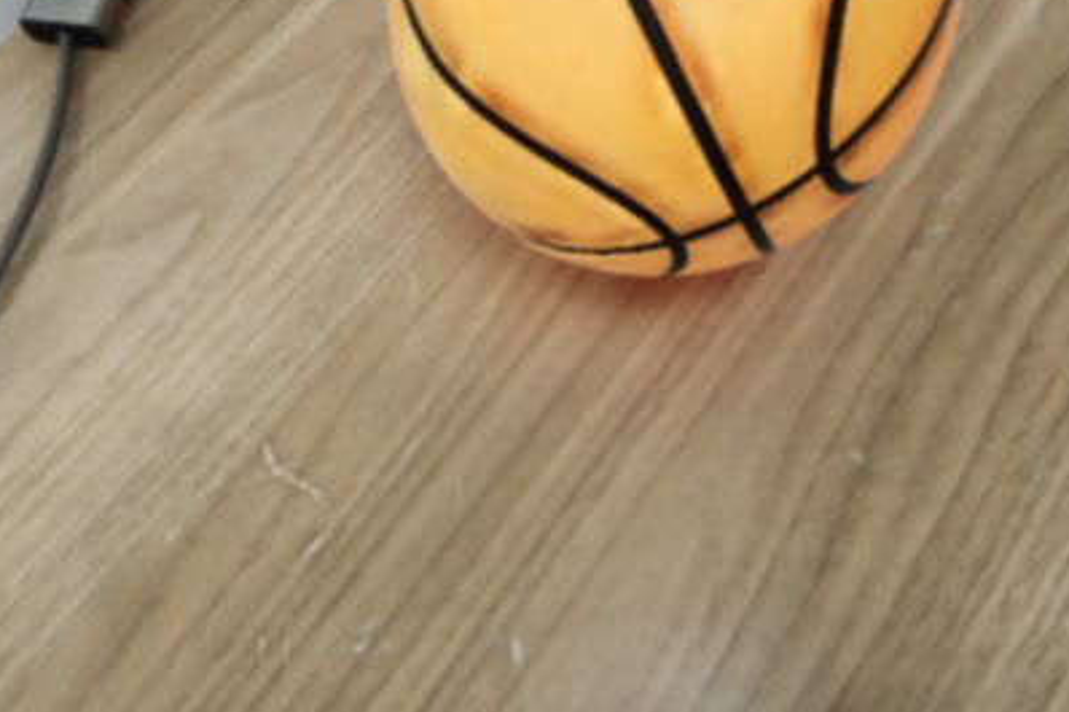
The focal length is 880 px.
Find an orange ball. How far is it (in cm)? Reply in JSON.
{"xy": [586, 22], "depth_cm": 14.4}
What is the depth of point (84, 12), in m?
0.266
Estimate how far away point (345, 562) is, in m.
0.209
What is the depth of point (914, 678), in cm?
19.4
